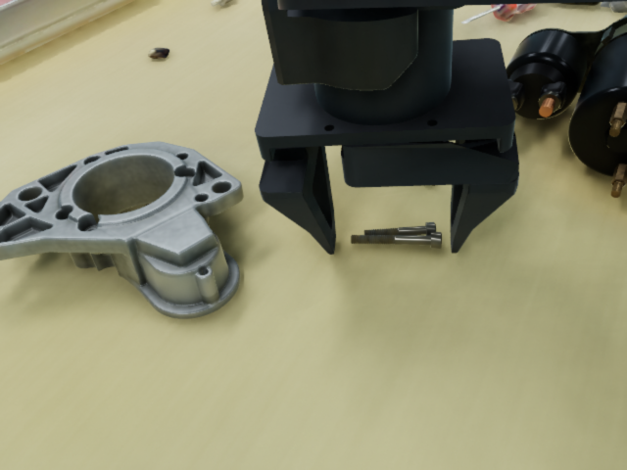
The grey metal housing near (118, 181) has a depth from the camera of 353 millimeters.
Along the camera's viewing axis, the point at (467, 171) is 235 millimeters out.
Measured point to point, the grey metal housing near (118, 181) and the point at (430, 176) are 202 millimeters apart.
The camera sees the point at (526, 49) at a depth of 392 millimeters.
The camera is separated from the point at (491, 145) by 234 millimeters.
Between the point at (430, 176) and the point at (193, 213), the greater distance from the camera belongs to the point at (193, 213).
